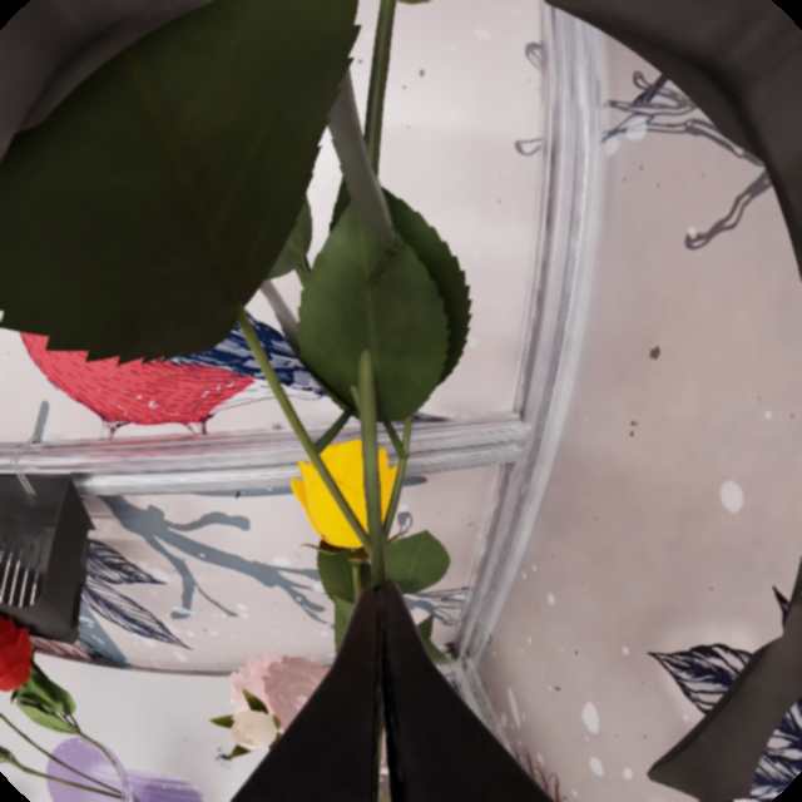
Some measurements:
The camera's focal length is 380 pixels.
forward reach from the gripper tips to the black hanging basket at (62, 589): 2.1 in.
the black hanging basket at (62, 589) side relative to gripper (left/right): Left.
